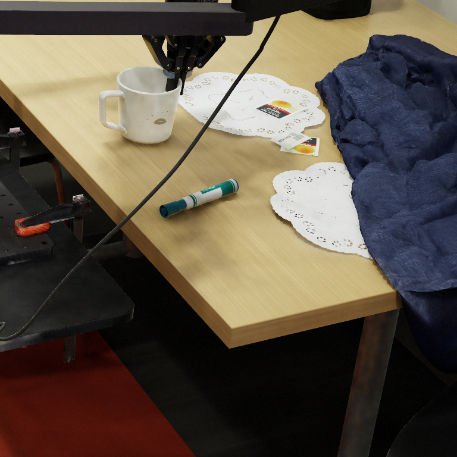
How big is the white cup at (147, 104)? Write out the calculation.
Real size ≈ 11.6 cm
Endpoints: (99, 94), (176, 111)
Size in pixels = √((176 − 99)² + (111 − 94)²) = 79 px
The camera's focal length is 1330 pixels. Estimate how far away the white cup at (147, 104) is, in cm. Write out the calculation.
Distance = focal length × real size / size in pixels = 1330 × 11.6 / 79 = 195.3 cm
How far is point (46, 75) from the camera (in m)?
2.129
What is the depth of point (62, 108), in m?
2.029
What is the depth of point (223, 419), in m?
2.600
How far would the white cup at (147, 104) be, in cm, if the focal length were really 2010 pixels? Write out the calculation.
Distance = focal length × real size / size in pixels = 2010 × 11.6 / 79 = 295.1 cm
